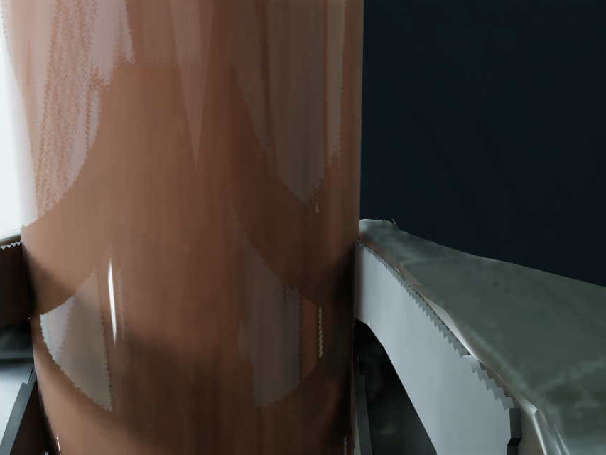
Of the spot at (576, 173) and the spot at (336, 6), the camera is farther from the spot at (576, 173).
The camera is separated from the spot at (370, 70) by 53.6 cm.
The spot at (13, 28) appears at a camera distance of 7.5 cm.
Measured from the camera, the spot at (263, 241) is 7.7 cm away.
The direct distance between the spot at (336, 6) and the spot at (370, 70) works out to 46.9 cm.
